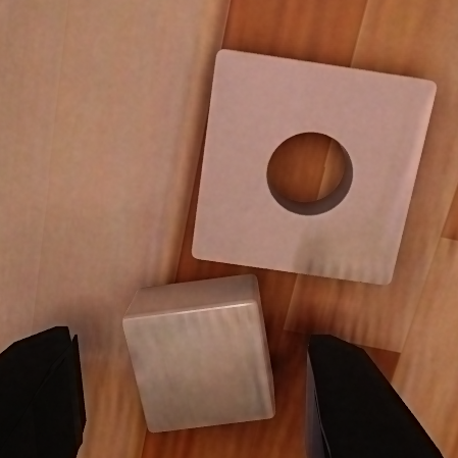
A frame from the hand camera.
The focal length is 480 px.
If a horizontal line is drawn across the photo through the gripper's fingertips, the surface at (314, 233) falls above it.
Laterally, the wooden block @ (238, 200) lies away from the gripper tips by 0.9cm to the right.
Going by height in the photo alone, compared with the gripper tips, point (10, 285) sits higher.
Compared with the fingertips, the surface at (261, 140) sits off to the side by 1.4cm to the right.
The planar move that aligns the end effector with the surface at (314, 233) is 2.5cm to the right and 3.0cm up.
